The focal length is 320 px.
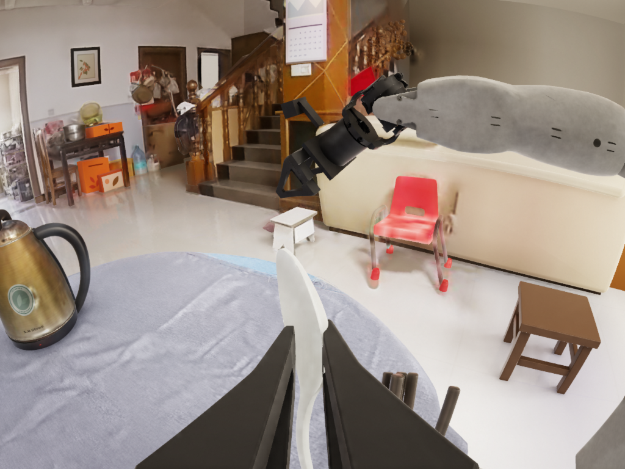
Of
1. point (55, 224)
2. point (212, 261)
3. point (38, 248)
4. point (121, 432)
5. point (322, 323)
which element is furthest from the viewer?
point (212, 261)

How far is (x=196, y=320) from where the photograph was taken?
524 mm

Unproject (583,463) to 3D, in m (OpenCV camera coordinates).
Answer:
(0.308, 0.260, 0.205)

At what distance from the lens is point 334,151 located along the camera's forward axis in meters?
0.45

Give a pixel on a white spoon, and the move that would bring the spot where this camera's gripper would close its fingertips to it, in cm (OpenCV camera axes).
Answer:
(308, 323), offset (0.0, -0.2, 0.6)

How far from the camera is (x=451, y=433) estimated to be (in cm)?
31.3

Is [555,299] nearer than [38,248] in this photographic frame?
No

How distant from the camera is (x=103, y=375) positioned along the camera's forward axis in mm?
382

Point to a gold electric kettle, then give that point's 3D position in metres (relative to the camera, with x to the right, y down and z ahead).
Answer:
(23,305), at (-0.478, 0.117, 0.374)

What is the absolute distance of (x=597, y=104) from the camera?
247mm

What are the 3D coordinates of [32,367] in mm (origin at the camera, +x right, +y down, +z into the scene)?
(-467, 222, 361)

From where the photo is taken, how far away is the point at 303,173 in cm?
44.7

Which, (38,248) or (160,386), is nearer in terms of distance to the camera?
(160,386)

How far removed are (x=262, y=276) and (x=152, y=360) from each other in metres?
0.30

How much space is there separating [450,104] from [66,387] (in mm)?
649

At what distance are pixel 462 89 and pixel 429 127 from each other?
6.4 cm

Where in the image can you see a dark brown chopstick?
(450, 403)

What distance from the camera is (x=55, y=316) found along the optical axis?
42.3 cm

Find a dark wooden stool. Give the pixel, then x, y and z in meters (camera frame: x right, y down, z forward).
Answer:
[562, 314], at (0.922, 0.294, 0.916)

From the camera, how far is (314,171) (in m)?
0.57

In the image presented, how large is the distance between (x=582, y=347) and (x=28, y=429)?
4.787 ft
